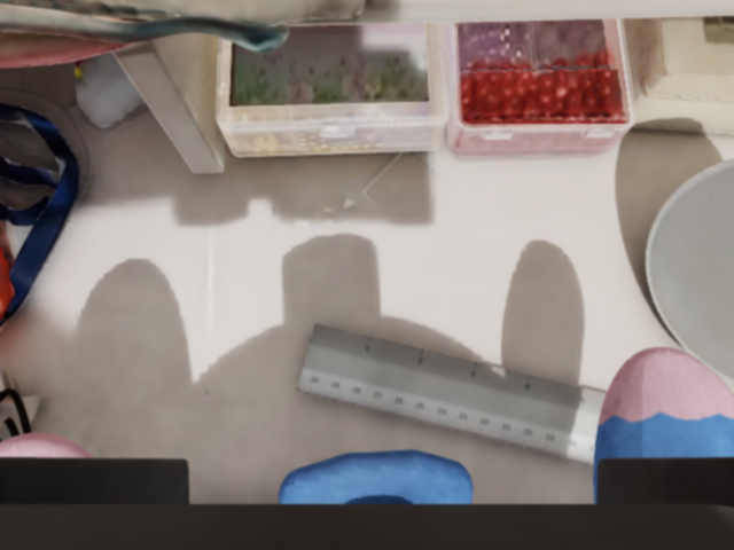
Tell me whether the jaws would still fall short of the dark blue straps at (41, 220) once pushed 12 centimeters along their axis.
Yes.
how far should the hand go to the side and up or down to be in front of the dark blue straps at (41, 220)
Left 16.0 centimeters, up 5.4 centimeters.
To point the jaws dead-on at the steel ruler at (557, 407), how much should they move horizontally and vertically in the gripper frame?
Right 8.3 centimeters, down 3.2 centimeters.
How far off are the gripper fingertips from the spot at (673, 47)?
Approximately 25.3 centimeters.
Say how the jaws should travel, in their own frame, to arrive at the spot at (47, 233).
Left 15.8 centimeters, up 4.8 centimeters, forward 18.0 centimeters.
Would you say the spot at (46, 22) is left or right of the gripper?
Left.
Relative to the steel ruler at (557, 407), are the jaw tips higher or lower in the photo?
Lower.
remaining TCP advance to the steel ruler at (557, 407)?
Approximately 16.2 centimeters.
